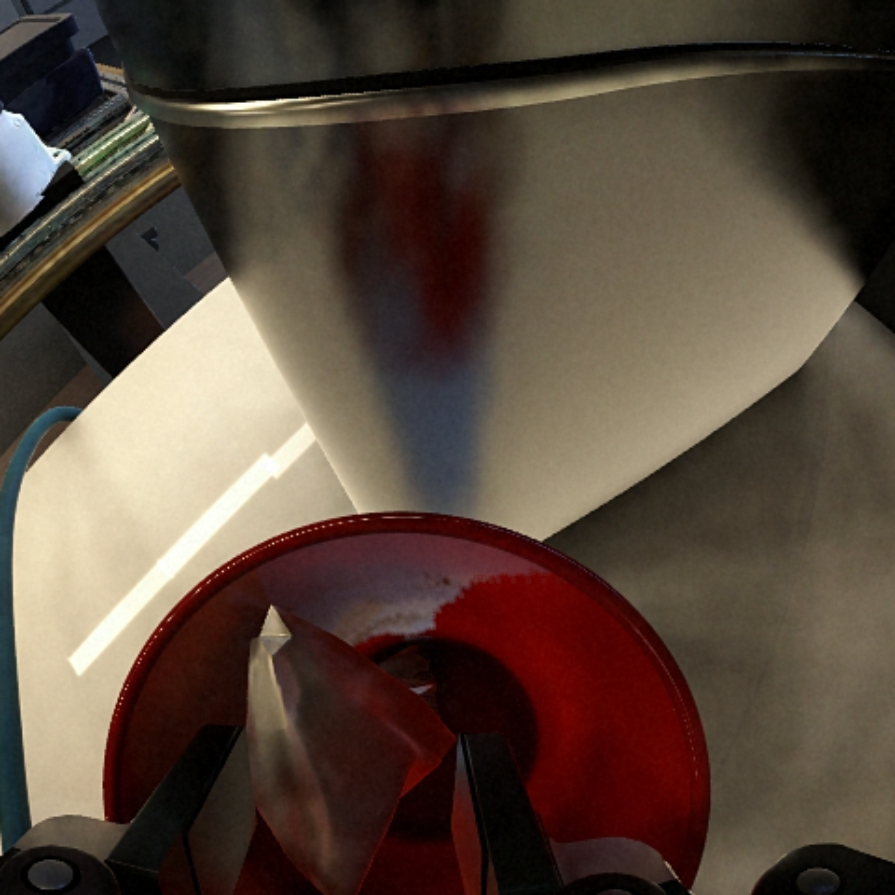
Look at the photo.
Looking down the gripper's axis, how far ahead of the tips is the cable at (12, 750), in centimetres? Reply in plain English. The gripper's remaining advance to be level with the cable at (12, 750) is 2.0 cm.
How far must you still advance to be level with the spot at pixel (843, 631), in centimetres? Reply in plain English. The along-axis distance from the fingertips to the spot at pixel (843, 631) works out to 7.3 cm.
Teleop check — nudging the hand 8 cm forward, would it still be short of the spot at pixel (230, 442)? Yes
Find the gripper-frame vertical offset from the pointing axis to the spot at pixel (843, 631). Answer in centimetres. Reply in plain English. The TCP, moving up or down in the end effector's frame to center on the spot at pixel (843, 631), needs to go 1.5 cm down.
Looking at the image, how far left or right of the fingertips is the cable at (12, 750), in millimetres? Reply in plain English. The left-right offset of the cable at (12, 750) with respect to the end effector is 89 mm left.
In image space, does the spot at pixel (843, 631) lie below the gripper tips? No.
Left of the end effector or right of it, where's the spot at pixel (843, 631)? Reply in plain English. The lateral correction needed for the spot at pixel (843, 631) is to the right.
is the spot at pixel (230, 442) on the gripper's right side No
